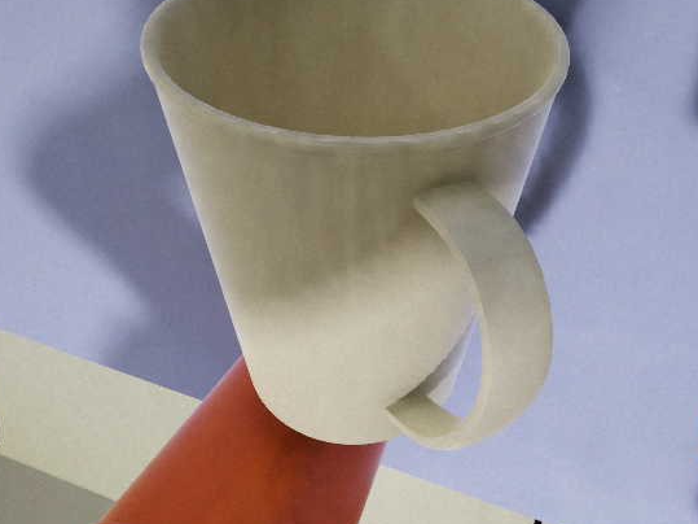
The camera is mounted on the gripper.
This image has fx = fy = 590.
- camera-to-point at (154, 496) distance: 17.7 centimetres.
- d(the point at (154, 496), the point at (303, 479)): 4.5 centimetres.
- 3D distance between the cream mug near (308, 166) and the point at (499, 56): 7.1 centimetres.
